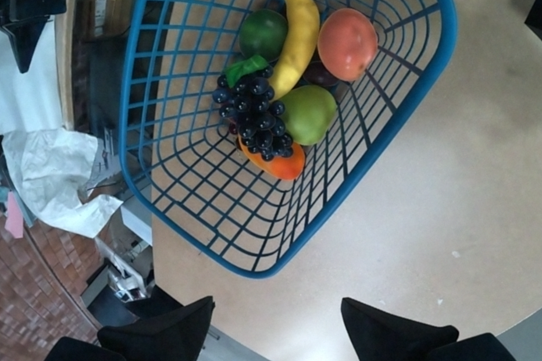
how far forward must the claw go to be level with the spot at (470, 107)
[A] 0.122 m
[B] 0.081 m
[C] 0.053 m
A

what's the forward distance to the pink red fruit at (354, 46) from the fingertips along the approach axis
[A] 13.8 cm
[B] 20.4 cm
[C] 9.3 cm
C

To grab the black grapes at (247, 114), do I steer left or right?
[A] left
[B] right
A

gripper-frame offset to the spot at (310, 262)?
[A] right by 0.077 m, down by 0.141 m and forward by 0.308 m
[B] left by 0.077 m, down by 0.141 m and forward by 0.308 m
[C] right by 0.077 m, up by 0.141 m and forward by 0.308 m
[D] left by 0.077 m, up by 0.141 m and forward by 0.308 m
A

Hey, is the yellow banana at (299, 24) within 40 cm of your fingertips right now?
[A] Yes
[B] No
A

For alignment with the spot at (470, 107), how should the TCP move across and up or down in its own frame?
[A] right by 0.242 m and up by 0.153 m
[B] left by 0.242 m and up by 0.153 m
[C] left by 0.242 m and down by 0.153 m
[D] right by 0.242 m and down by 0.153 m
A

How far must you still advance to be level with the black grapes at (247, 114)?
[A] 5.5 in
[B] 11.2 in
A

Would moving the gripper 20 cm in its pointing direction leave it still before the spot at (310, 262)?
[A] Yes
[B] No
A

